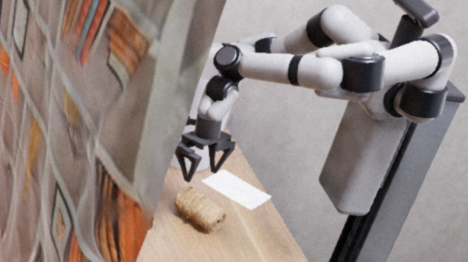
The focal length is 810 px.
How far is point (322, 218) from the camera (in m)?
3.082
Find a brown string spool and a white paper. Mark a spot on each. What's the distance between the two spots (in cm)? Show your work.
Brown string spool: pixel (192, 200), depth: about 185.0 cm
White paper: pixel (221, 180), depth: about 206.1 cm
Offset in the image plane: about 10.0 cm
Depth offset = 206.1 - 185.0 = 21.1 cm
Total distance = sqrt(offset in the image plane^2 + depth offset^2) = sqrt(10.0^2 + 21.1^2) = 23.3 cm
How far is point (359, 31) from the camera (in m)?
1.988
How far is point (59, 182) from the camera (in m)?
1.153
